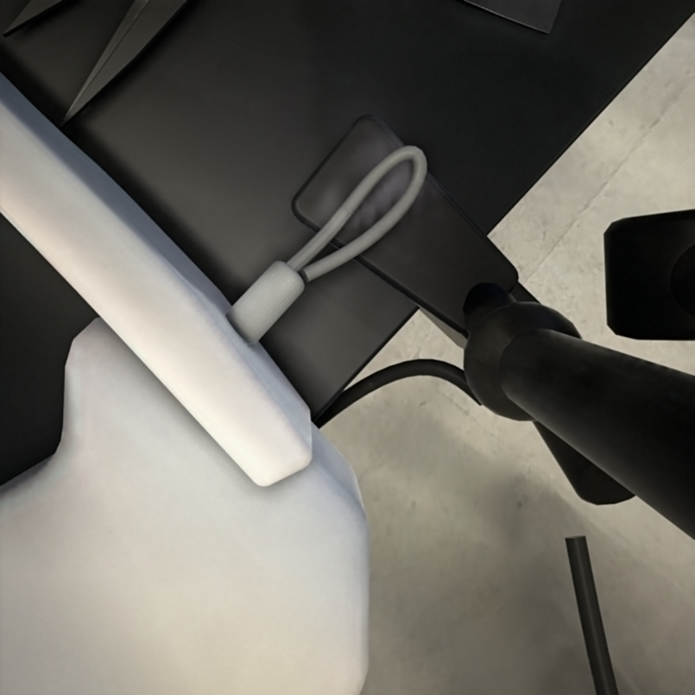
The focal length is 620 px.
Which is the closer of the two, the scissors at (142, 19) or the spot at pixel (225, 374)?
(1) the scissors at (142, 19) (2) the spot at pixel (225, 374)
(2)
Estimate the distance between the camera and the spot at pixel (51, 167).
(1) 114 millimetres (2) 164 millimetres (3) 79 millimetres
(1)
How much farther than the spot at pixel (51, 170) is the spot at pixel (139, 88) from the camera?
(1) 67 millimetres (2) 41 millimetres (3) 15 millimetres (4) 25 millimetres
(2)
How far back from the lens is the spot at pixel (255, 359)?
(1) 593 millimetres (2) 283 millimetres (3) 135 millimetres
(3)
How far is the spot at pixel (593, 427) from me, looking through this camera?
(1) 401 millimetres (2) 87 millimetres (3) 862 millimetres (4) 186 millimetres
(2)
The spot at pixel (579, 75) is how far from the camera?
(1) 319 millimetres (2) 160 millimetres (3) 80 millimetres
(2)
